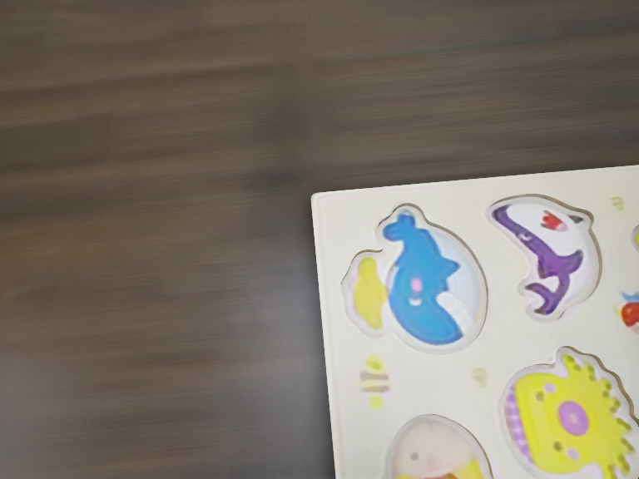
Work out how far pixel (557,320) is from the camera's viewpoint. I need it in centimeters. -> The camera is 21.1 cm from pixel (557,320).
Is pixel (117,337) less than 10 cm out from the lens? Return a boolean. -> False
How far away does pixel (582,147) sit from the point where this was shot, in centimeters? -> I'd estimate 25.5 cm.
Please identify which of pixel (576,35) and pixel (474,336) is nearest the camera. -> Going with pixel (474,336).
